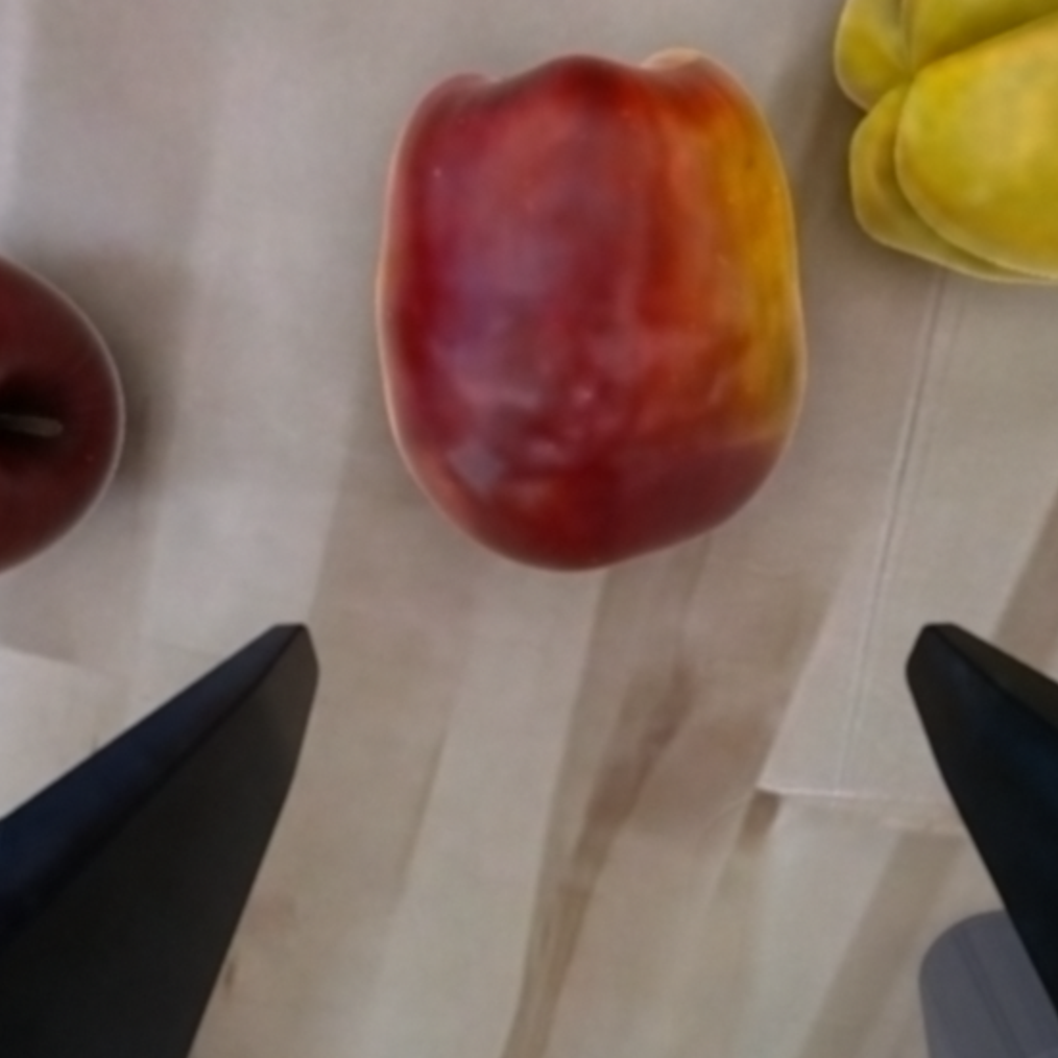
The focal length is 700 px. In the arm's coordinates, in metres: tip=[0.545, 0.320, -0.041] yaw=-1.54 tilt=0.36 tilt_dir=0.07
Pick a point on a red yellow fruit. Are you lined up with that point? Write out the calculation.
Red yellow fruit: pixel (538, 363)
Going straight down, the gripper lands at: (605, 558)
Error right in the picture ≈ -0.011 m
Error up in the picture ≈ 0.034 m
Picture right, in the arm's axes = (cos(yaw), sin(yaw)) = (cos(-1.54), sin(-1.54)) = (0.031, -1.000)
Picture up, in the arm's axes = (-sin(yaw), cos(yaw)) = (1.000, 0.031)
Move = error right × picture right + error up × picture up = -0.011 × (0.031, -1.000) + 0.034 × (1.000, 0.031) = (0.034, 0.012) m
Goal = tip + move = (0.545, 0.320) + (0.034, 0.012) = (0.579, 0.332) m
Length of the move = √(0.034² + 0.012²) = 0.036 m
Lined up (within 0.02 m)? 0.036 ≥ 0.02, so no
